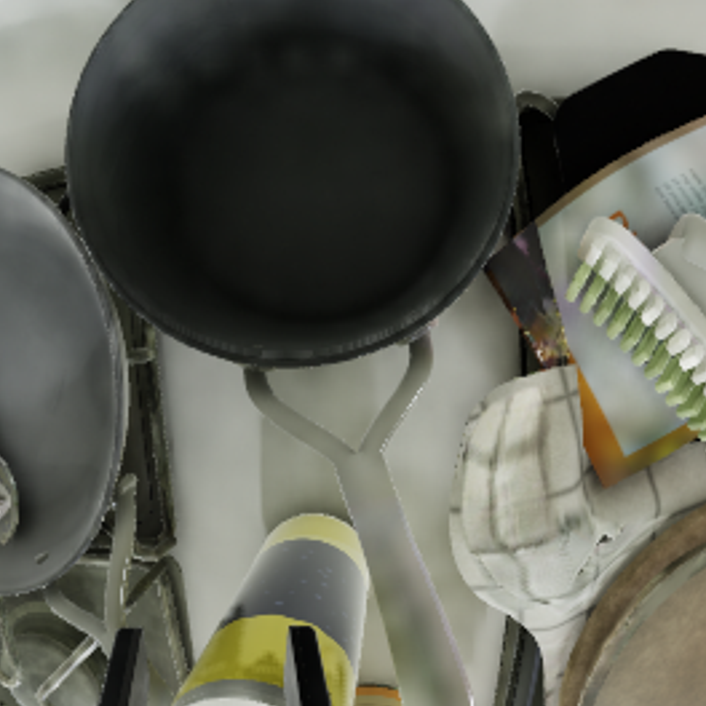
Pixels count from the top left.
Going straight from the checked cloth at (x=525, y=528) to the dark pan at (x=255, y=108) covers 22.6 cm.
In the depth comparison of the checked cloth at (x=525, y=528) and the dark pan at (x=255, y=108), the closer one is the checked cloth.
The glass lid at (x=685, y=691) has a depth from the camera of 18.8 cm.
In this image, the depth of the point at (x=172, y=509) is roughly 27.3 cm.
